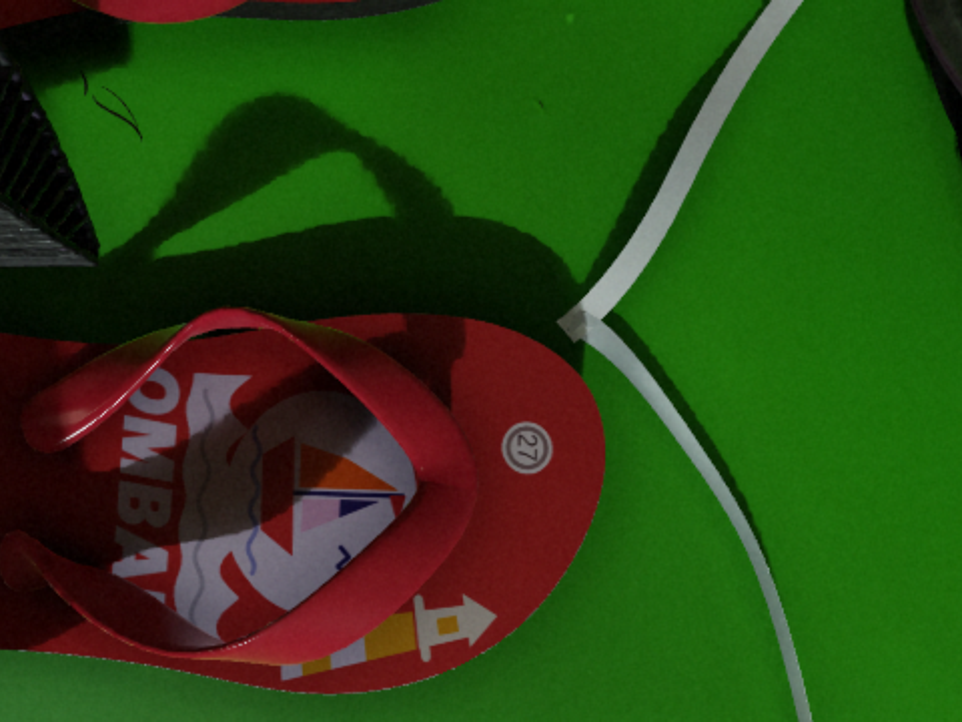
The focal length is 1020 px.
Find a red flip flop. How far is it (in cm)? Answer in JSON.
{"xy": [201, 508], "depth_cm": 20.3}
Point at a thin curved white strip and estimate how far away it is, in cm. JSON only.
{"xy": [706, 129], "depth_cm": 25.4}
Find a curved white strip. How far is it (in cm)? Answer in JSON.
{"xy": [614, 345], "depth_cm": 24.3}
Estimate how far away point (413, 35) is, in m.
0.248
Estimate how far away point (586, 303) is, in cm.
24.4
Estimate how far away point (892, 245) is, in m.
0.271
